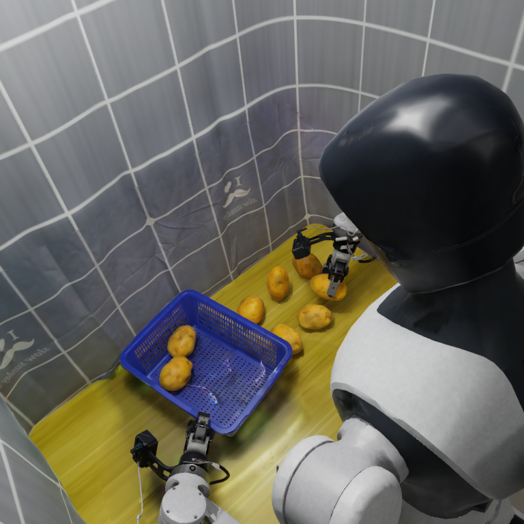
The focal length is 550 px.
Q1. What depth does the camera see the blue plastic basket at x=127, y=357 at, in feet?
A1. 4.2

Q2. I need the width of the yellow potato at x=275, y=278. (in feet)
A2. 0.2

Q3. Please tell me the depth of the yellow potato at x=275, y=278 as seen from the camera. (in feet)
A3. 4.6

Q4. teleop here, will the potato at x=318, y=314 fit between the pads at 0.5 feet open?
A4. yep

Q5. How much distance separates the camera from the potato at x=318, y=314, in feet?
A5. 4.5

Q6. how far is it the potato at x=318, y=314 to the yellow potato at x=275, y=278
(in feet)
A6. 0.5

